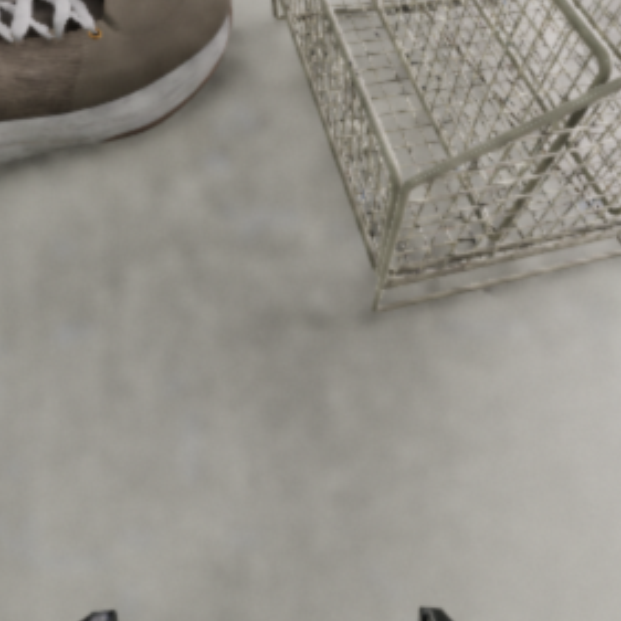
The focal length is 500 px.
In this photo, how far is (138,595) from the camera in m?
0.222

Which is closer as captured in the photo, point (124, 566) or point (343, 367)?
point (124, 566)

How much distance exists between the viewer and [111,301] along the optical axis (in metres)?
0.268

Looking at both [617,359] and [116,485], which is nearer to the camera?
[116,485]

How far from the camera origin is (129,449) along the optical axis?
0.793ft

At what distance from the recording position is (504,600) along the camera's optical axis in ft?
0.731

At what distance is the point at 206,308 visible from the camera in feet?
0.879

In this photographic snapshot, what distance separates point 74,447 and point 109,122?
0.180 meters

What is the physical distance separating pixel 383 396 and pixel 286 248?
3.80 inches

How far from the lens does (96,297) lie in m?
0.269

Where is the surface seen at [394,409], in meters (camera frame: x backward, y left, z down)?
(-0.251, -0.042, 0.046)

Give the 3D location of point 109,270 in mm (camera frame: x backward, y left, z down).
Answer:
(-275, 106, -23)

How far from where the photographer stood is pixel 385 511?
0.234 metres

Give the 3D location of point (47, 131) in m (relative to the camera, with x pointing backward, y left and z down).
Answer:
(-0.281, 0.148, -0.103)

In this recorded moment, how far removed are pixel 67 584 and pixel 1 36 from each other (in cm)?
25.7

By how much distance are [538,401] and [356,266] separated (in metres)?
0.116

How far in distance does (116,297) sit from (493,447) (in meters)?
0.203

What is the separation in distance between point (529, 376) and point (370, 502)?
0.102 metres

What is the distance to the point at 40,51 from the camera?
0.829ft

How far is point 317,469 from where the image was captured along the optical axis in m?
0.240
